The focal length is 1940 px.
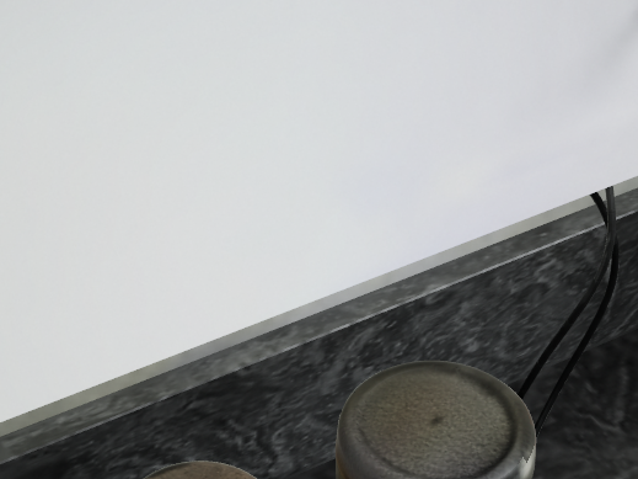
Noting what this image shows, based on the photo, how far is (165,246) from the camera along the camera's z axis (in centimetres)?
53.3

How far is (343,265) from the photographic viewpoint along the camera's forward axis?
578 mm

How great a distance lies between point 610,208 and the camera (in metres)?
1.040

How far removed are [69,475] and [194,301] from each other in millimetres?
508

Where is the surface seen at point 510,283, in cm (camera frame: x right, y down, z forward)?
(11.4, 2.6, 115.0)

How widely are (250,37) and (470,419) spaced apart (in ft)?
1.372

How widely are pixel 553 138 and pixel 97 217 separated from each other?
0.514 feet

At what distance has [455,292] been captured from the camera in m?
1.127

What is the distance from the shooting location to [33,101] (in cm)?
48.1

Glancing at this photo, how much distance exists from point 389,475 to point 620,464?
0.330 m

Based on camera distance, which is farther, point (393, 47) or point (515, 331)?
point (515, 331)

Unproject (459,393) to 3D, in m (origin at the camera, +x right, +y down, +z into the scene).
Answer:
(0.065, 0.072, 0.905)

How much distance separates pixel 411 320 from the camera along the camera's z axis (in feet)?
3.673

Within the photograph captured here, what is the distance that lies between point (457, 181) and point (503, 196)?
0.022 meters

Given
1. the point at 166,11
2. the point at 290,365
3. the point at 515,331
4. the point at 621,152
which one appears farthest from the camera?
the point at 515,331

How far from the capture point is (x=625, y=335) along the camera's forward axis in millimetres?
1244

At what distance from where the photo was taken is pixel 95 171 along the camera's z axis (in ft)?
1.655

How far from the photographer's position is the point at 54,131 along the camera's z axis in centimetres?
48.9

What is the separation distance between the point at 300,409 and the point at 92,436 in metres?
0.136

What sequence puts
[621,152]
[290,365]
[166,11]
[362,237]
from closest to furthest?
1. [166,11]
2. [362,237]
3. [621,152]
4. [290,365]

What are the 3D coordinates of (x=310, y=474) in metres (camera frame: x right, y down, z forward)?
(-0.005, 0.139, 1.145)

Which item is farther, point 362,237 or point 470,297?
point 470,297

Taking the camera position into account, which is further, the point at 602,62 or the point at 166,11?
the point at 602,62
